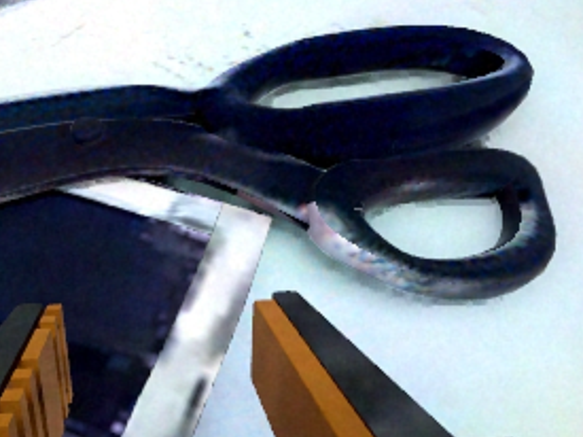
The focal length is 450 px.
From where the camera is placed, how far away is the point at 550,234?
13.5 centimetres

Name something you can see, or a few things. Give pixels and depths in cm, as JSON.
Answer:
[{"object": "black scissors", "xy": [314, 172], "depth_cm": 12.8}]

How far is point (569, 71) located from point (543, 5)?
1.40 inches

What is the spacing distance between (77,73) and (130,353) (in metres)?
0.102

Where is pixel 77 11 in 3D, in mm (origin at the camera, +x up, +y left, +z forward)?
(78, 82, 161)

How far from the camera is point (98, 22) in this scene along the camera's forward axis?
0.524 ft

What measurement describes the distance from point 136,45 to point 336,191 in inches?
3.63

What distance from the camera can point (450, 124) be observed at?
14.1cm

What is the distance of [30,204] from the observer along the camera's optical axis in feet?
0.354

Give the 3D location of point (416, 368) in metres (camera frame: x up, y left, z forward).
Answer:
(-0.036, -0.026, 0.114)

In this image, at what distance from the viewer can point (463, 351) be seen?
0.393ft

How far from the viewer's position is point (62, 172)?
110mm

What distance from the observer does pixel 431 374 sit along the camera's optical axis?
0.114 meters

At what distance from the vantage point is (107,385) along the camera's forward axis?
0.088 meters
